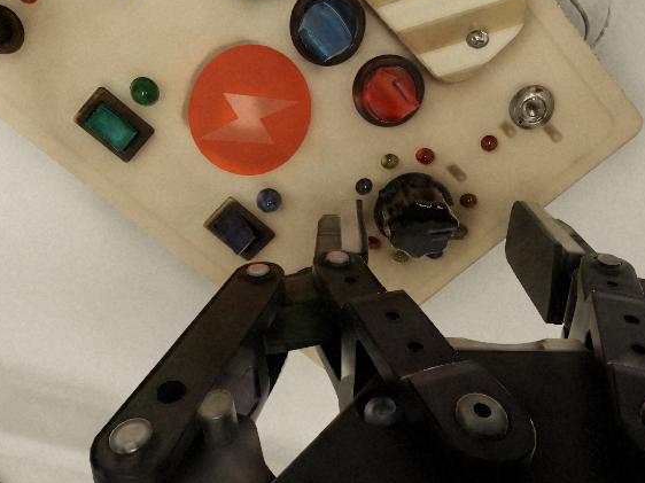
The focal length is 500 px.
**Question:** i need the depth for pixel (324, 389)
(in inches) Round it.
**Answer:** 10 inches.

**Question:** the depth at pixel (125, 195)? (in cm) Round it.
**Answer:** 18 centimetres.

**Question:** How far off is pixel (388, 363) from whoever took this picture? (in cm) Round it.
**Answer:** 8 centimetres.

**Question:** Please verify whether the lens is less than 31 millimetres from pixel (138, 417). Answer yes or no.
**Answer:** No.

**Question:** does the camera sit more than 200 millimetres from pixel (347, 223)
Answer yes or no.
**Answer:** No.

